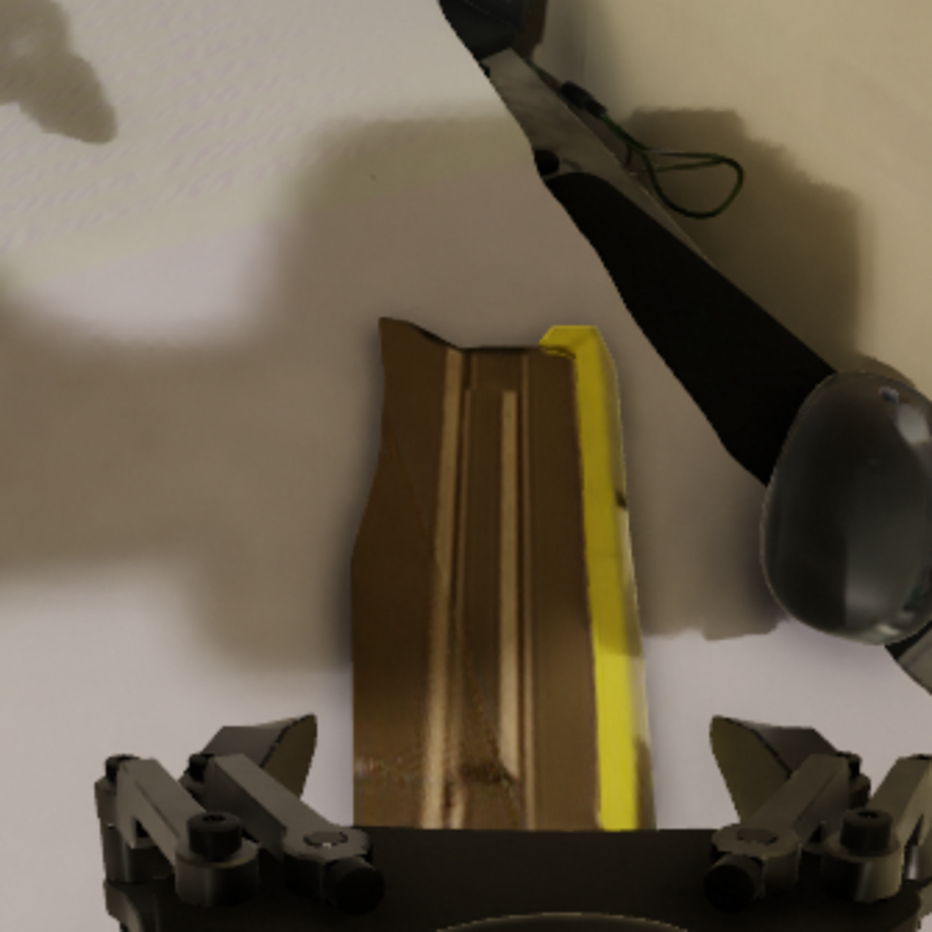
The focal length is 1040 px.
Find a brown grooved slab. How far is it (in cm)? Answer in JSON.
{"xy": [527, 705], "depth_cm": 25.6}
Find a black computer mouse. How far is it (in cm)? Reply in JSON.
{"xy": [874, 474], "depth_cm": 27.4}
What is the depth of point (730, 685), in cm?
26.7
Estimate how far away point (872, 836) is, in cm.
10.9
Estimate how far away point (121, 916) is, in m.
0.145
